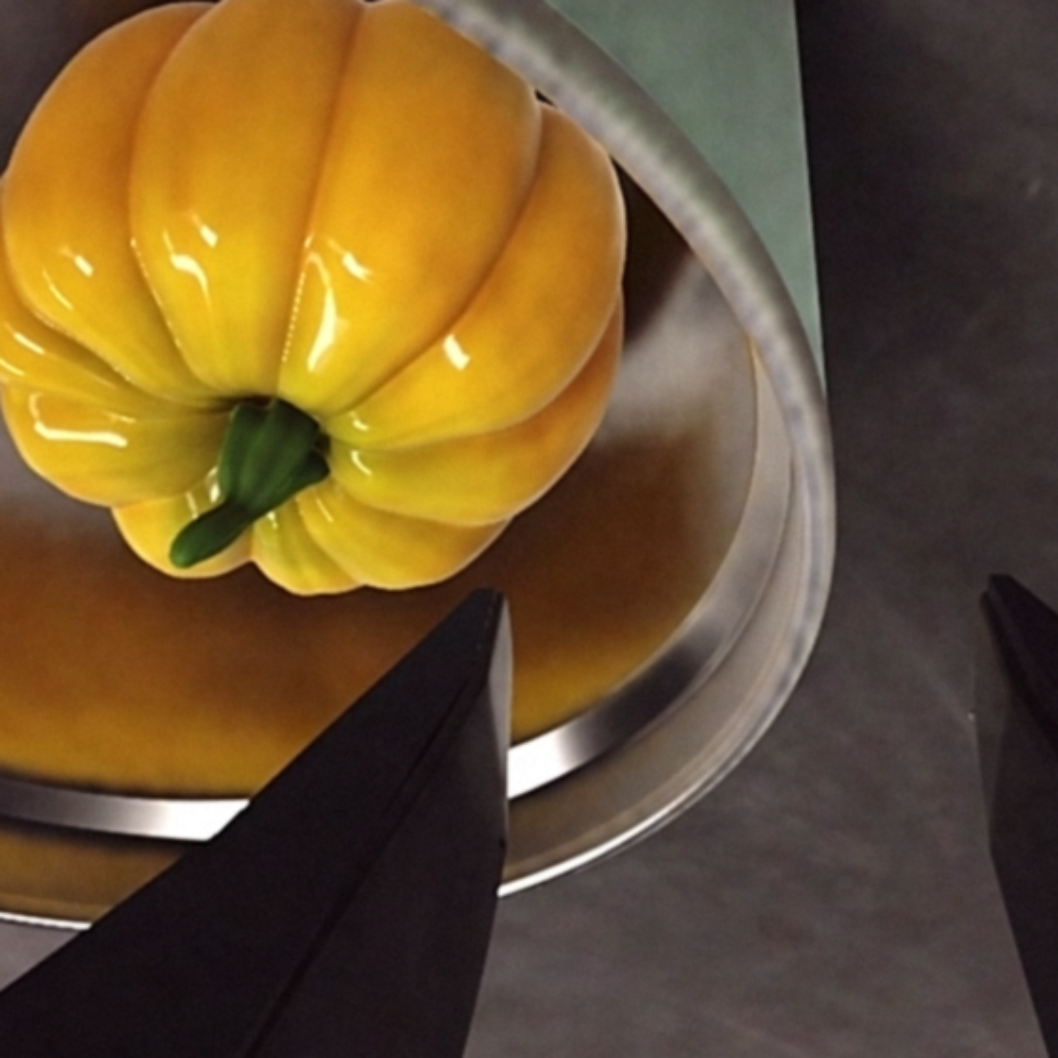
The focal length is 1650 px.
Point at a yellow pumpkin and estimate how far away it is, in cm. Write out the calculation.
Pixel: (204, 220)
Endpoints: (49, 88), (545, 492)
Apparent size = √((545 − 49)² + (492 − 88)²) = 640 px
True size ≈ 7.6 cm
Distance = focal length × true size ÷ apparent size = 1650 × 7.6 ÷ 640 = 19.6 cm
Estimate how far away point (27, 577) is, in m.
0.24
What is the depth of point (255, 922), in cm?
8.7
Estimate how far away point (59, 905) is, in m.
0.21
